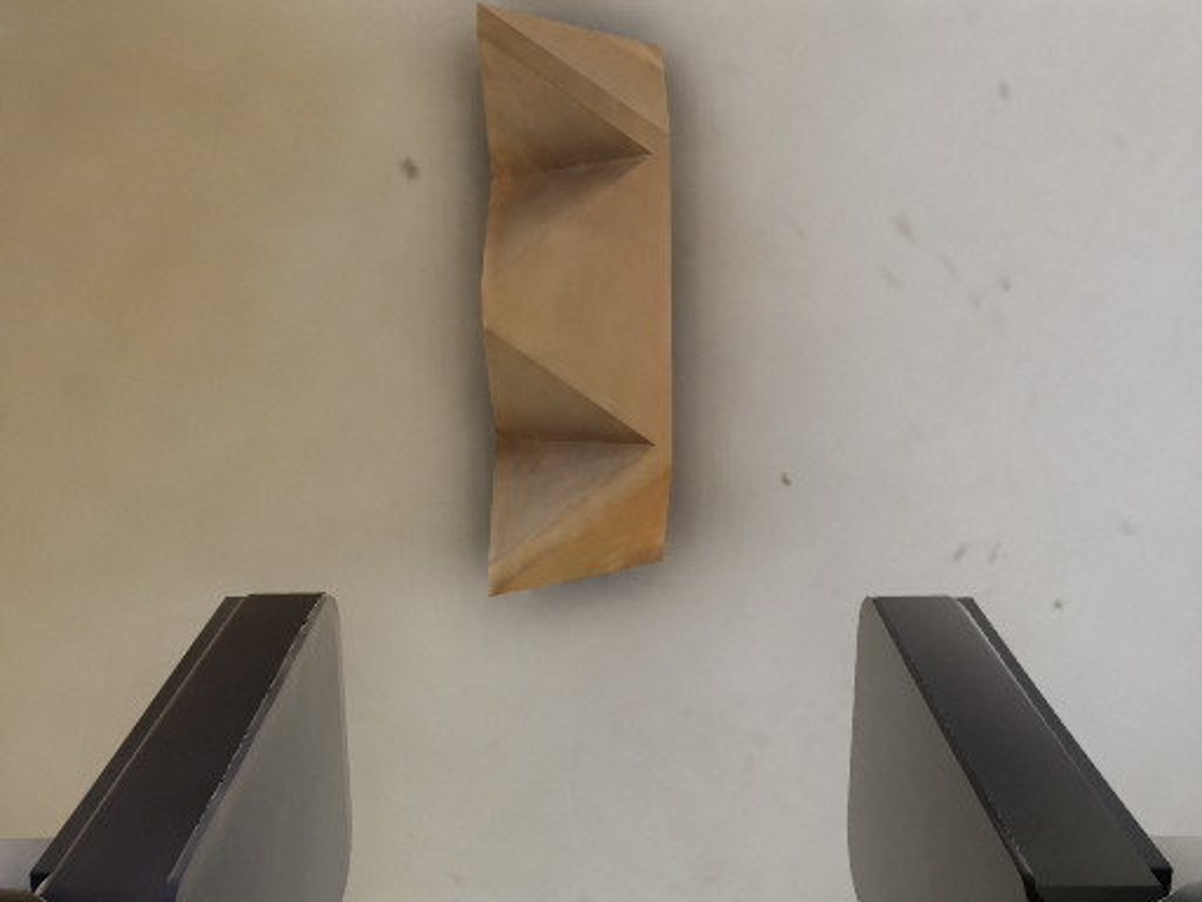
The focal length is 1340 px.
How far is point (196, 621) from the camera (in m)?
0.171
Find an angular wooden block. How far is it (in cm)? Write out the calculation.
Pixel: (599, 358)
Opposite edges: (572, 25), (582, 577)
Size in the image = sqrt((582 - 572)^2 + (577 - 25)^2) = 552 px
Real size: about 6.2 cm
Distance from the camera = focal length * real size / size in the image = 1340 * 6.2 / 552 = 15.1 cm
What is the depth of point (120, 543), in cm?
17.0
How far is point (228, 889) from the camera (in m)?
0.065
